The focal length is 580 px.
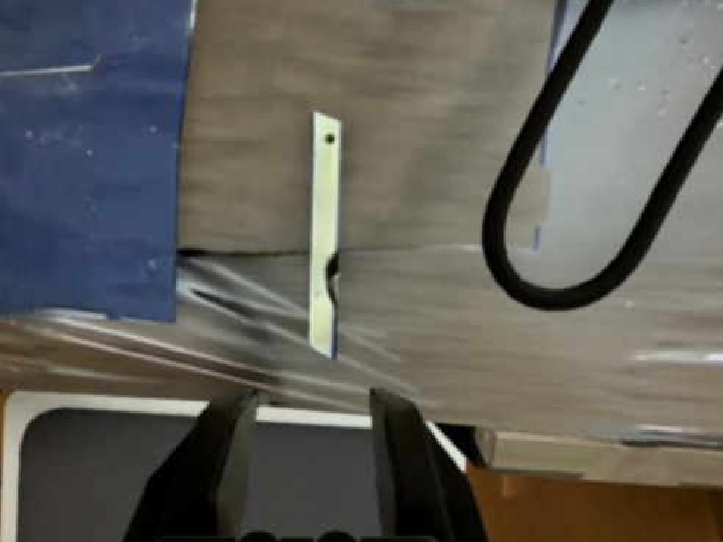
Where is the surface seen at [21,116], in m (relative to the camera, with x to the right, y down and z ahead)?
(-0.113, -0.051, 0.185)

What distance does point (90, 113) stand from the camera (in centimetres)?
18.6

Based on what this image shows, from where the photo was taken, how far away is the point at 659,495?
105.9cm

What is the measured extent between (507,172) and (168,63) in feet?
0.398

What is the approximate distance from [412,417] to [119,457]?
1.472 feet

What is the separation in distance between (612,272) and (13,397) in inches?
20.86

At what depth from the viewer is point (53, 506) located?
503mm

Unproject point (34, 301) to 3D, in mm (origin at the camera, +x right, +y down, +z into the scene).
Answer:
(-115, 11, 199)

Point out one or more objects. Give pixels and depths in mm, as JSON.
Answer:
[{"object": "metal pot", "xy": [591, 288], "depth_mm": 127}]

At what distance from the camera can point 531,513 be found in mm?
1056

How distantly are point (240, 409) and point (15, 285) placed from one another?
0.116 m

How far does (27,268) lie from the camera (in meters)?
0.196

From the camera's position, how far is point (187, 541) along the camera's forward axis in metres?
0.073

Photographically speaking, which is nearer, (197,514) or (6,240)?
(197,514)

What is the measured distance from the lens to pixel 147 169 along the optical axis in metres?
0.191

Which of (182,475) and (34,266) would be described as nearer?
(182,475)

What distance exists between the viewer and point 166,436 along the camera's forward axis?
0.496 metres
